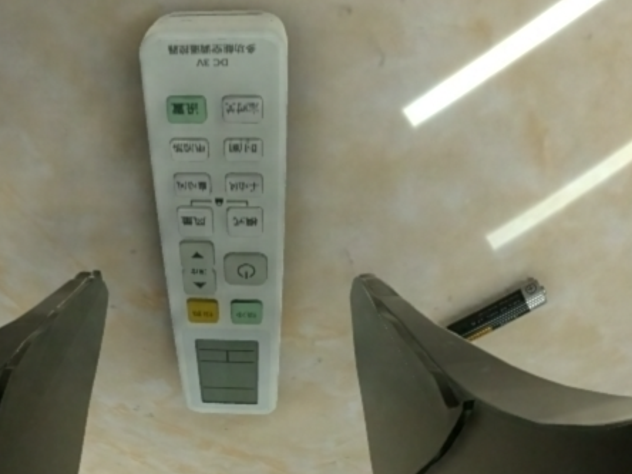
The black battery seen at column 524, row 303 lies at a distance from the white remote control seen at column 221, row 167 of about 12.4 centimeters.
The depth of the black battery seen at column 524, row 303 is 19.8 centimeters.
Between the spot at column 619, row 245 and the white remote control seen at column 221, row 167, the one lying at greater depth is the spot at column 619, row 245.
From the viewpoint, the spot at column 568, row 279 is farther than the spot at column 0, row 198 by approximately 4.0 centimeters.
Along the camera's viewing axis, the spot at column 246, row 188 is 14.5 centimeters out.
The estimated distance from the spot at column 0, row 198 to the spot at column 246, row 188 is 9.0 centimeters.
